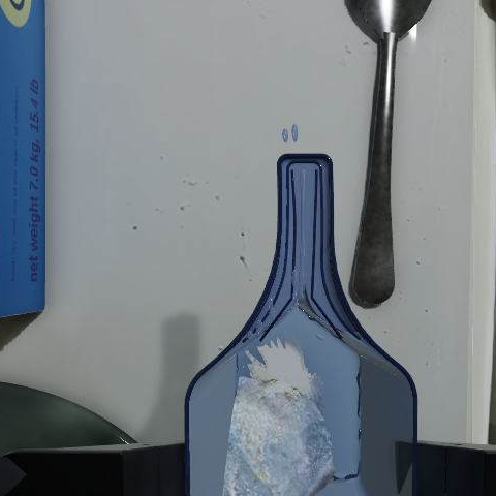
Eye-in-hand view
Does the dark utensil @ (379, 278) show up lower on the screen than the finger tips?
no

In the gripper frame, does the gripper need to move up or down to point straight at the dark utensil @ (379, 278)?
up

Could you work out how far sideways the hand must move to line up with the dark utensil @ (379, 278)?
right 1.4 inches

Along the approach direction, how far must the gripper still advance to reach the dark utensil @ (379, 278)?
2.6 inches

